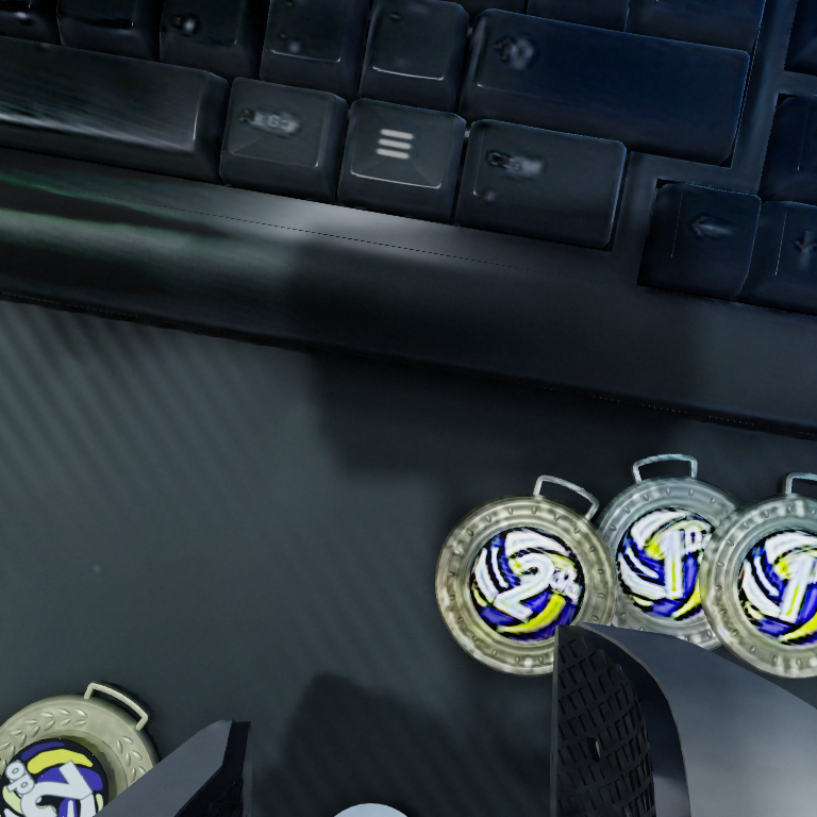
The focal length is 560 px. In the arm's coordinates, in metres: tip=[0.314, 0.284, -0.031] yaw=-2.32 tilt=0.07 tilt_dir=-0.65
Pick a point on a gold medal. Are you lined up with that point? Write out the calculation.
Gold medal: pixel (538, 569)
Going straight down, the gripper lands at: (404, 675)
Error right in the image ≈ 0.026 m
Error up in the image ≈ 0.023 m
Image right, in the arm's axes = (cos(yaw), sin(yaw)) = (cos(-2.32), sin(-2.32)) = (-0.681, -0.732)
Image up, in the arm's axes = (-sin(yaw), cos(yaw)) = (0.732, -0.681)
Move = error right × image right + error up × image up = 0.026 × (-0.681, -0.732) + 0.023 × (0.732, -0.681) = (-0.001, -0.035) m
Target = tip + move = (0.314, 0.284) + (-0.001, -0.035) = (0.313, 0.249) m
Distance to move = √((-0.001)² + (-0.035)²) = 0.035 m
Lined up (within 0.02 m)? 0.035 ≥ 0.02, so no
